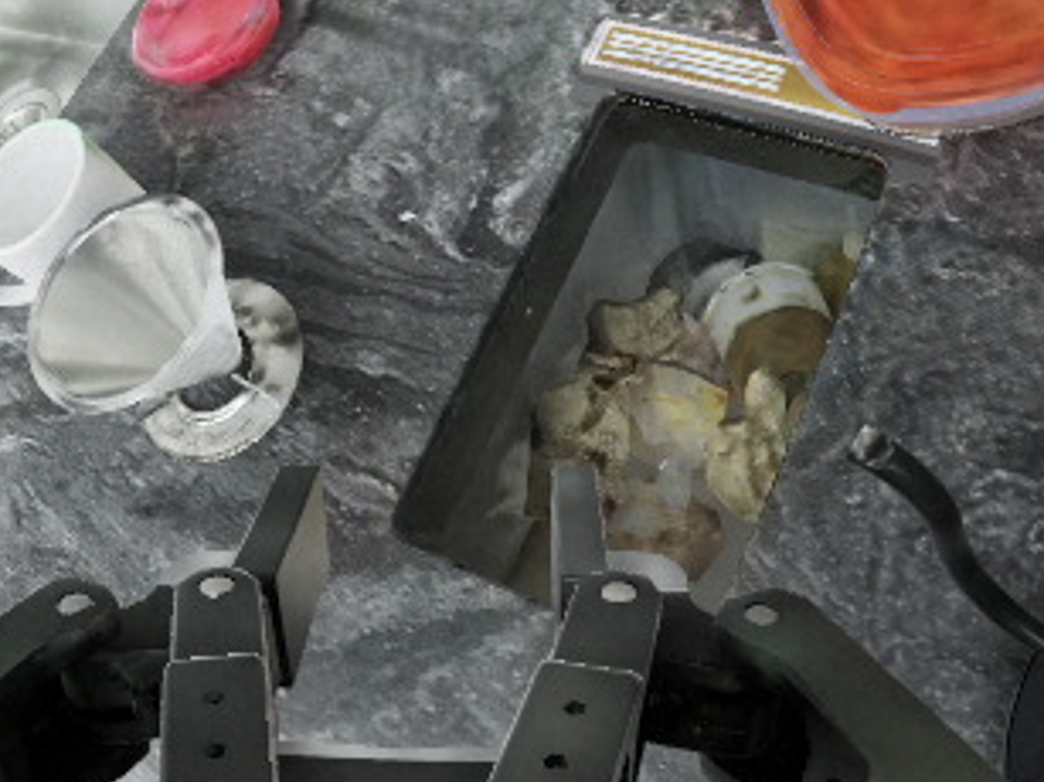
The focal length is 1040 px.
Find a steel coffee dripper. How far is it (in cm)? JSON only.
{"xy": [130, 334], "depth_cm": 47.9}
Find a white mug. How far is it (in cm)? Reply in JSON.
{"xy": [25, 212], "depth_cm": 52.4}
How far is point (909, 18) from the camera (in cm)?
40.9
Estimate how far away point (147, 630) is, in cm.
13.1
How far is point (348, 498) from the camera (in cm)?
45.4
